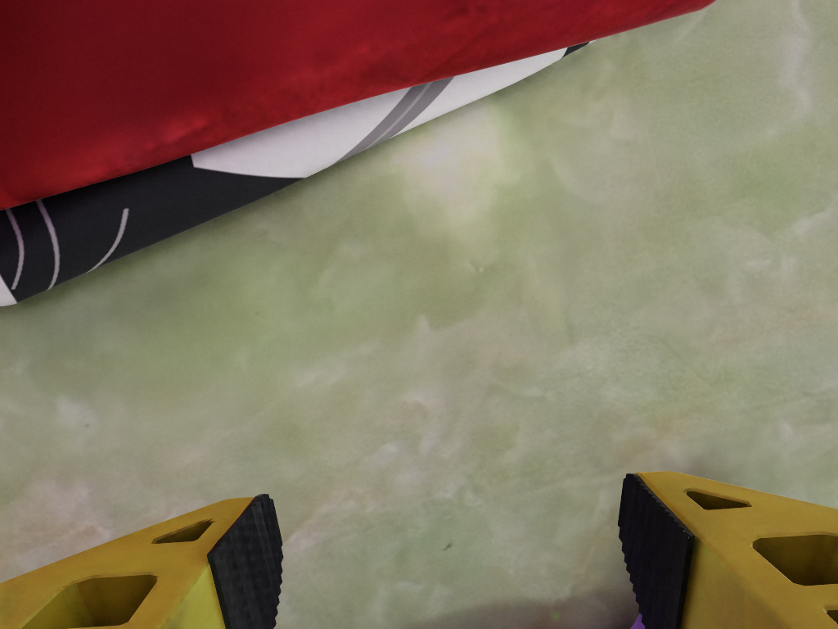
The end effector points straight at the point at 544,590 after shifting 3.7 cm right and 10.8 cm down.
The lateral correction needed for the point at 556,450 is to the right.
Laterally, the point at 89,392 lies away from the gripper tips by 10.8 cm left.
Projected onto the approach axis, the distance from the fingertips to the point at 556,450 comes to 9.6 cm.
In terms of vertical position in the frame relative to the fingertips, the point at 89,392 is further up.
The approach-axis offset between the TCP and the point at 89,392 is 10.7 cm.
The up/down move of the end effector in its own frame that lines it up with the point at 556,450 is 7.1 cm down.
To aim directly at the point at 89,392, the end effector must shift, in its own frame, down.
